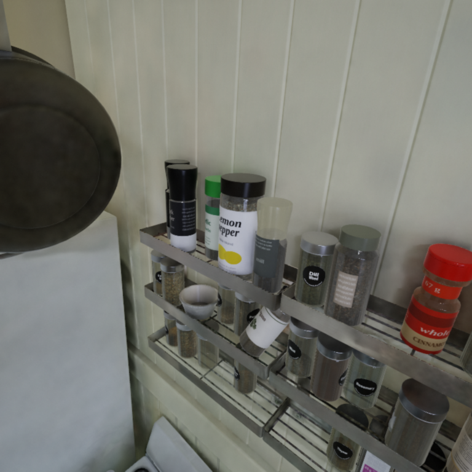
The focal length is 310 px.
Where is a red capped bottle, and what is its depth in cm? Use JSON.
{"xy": [426, 324], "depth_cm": 32.1}
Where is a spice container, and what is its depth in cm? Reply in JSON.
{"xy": [273, 268], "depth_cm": 41.0}
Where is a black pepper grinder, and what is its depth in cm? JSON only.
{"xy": [185, 207], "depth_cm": 49.1}
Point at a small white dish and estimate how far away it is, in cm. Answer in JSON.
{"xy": [190, 297], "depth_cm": 60.0}
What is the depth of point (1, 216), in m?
0.353
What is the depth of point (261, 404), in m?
0.615
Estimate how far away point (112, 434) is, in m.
0.869
